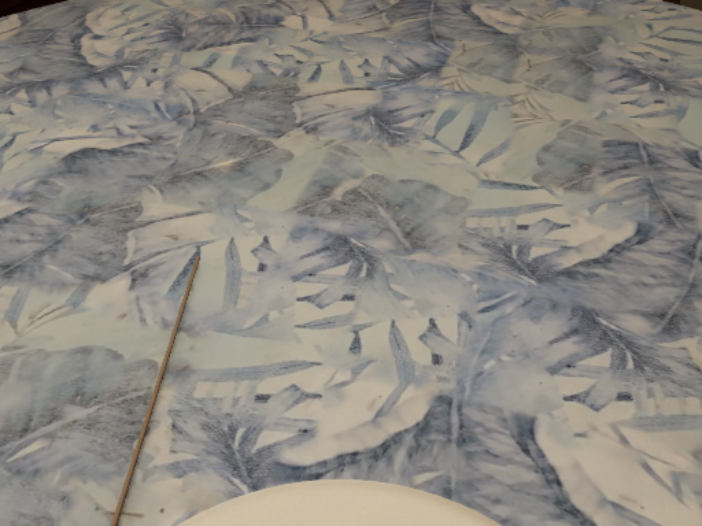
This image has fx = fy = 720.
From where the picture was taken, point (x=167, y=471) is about 369 mm away.
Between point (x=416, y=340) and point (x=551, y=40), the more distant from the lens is point (x=551, y=40).
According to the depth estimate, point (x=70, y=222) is 530 mm from the camera.
